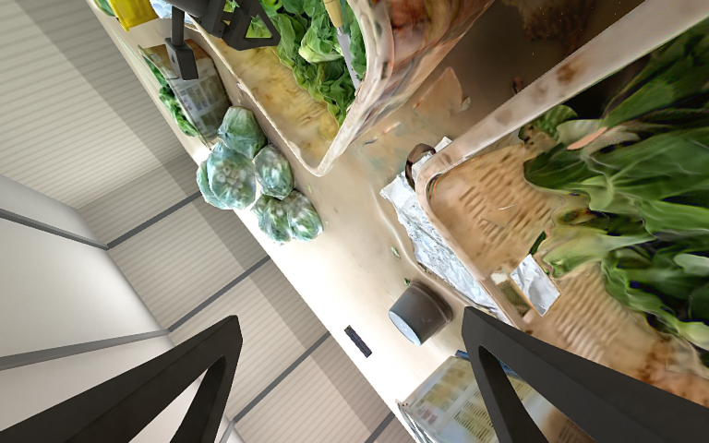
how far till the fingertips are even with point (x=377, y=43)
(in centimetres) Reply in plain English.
Ignoring sideways offset, point (x=377, y=43) is ahead of the fingertips along the gripper's pointing direction by 25.8 cm.

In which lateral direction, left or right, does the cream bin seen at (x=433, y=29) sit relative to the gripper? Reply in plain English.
The side of the gripper that the cream bin seen at (x=433, y=29) is on is the right.

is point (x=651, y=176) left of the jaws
no

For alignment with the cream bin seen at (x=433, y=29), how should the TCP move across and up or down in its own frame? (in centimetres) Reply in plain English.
In the tool frame, pointing the fingers straight at the cream bin seen at (x=433, y=29) calls for a shift of 11.7 cm right and 18.3 cm up.

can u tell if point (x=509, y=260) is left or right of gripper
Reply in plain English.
To grasp point (x=509, y=260), the jaws have to slide right.

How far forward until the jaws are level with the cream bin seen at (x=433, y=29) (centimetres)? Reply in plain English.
In the pointing direction, the distance still to close between the jaws and the cream bin seen at (x=433, y=29) is 35.8 cm.

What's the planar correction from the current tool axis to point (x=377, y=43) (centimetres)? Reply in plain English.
The in-plane displacement from the gripper axis to point (x=377, y=43) amounts to 3.1 cm right and 14.6 cm up.

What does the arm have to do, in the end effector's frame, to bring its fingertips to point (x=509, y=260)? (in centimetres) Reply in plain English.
In the gripper frame, the offset from the fingertips to point (x=509, y=260) is 22.9 cm right, 12.0 cm down and 25.8 cm forward.

